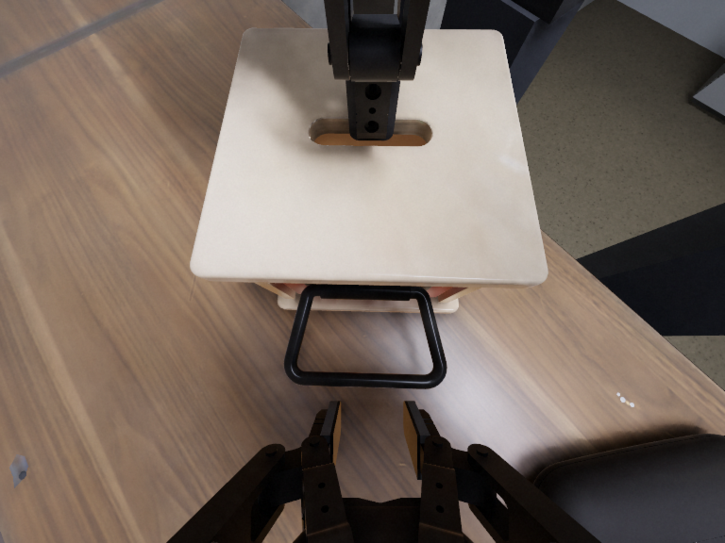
What does the arm have to do, in the gripper's frame, to bring its fingertips to point <59, 517> in cm?
21.6cm to the left, 7.6cm down and 1.6cm forward from the fingertips.
Is point <197, 287> less than 10cm away from the gripper tips or not?
no
State the distance between the gripper fingertips and point <431, 294>. (in cm)
9.6cm away.
